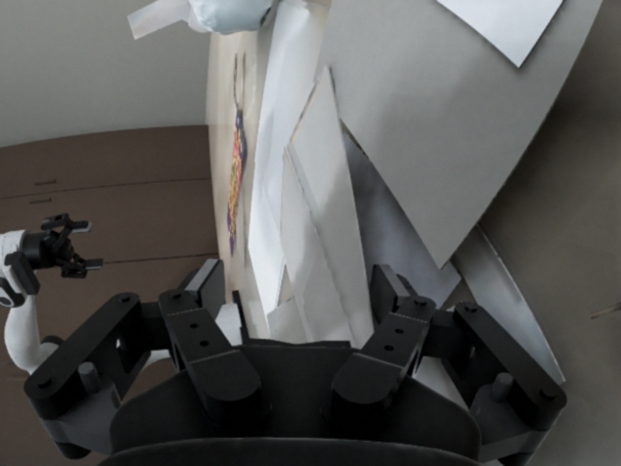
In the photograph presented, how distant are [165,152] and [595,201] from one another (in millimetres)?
2070

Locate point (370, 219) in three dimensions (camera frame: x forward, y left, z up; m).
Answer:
(0.182, -0.034, 0.008)

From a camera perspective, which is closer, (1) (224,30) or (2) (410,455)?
(2) (410,455)

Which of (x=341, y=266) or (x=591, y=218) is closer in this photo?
(x=591, y=218)

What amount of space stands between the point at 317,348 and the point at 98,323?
0.224 feet

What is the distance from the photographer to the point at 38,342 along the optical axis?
0.621 metres

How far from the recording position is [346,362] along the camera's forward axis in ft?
0.216

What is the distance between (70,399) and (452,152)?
0.383ft

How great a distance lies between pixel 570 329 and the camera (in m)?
0.072

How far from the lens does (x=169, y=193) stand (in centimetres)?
167.6

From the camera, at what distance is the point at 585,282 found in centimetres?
6.8

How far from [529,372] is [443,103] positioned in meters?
0.077

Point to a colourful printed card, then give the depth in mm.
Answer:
(237, 137), 639 mm

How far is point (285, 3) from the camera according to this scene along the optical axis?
11.44 inches

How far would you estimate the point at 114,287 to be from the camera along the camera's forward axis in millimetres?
1321

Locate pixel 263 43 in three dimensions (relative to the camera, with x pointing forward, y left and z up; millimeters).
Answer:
(411, 69, 278)

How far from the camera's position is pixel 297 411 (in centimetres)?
6.1

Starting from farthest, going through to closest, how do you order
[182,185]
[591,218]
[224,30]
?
[182,185] > [224,30] > [591,218]
